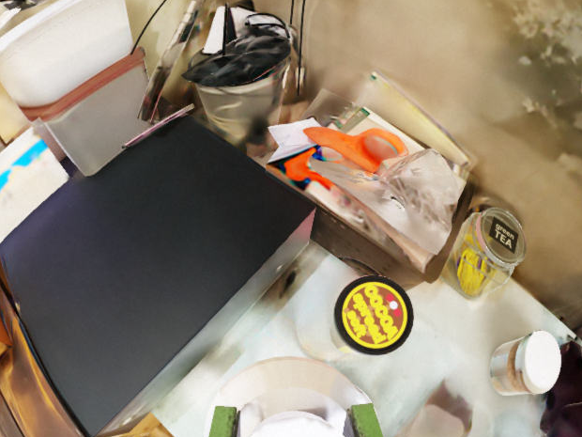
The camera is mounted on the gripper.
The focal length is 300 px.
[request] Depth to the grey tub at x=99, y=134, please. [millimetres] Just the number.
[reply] 376
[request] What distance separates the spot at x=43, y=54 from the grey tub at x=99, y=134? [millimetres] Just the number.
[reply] 159
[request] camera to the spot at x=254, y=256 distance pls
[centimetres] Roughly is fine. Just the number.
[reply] 35
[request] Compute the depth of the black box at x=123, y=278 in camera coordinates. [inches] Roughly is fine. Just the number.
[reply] 13
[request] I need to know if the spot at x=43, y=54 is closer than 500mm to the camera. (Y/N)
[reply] Y
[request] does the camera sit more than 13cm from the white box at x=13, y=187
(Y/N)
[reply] Y
